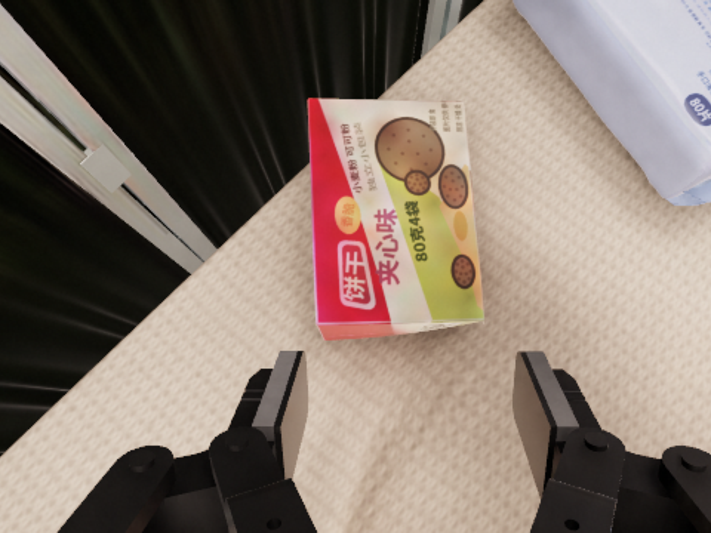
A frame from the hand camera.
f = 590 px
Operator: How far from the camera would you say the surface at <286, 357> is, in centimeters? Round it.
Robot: The camera is 16cm from the surface at <286, 357>.
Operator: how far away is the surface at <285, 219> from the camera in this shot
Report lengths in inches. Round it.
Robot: It's about 16in away.
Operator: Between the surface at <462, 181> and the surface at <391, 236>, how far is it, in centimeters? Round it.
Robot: About 6cm.
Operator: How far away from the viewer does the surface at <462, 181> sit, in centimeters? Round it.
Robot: 37cm, roughly.
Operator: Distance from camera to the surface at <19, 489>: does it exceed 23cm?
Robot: yes
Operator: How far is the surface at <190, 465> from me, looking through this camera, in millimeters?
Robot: About 131mm from the camera.
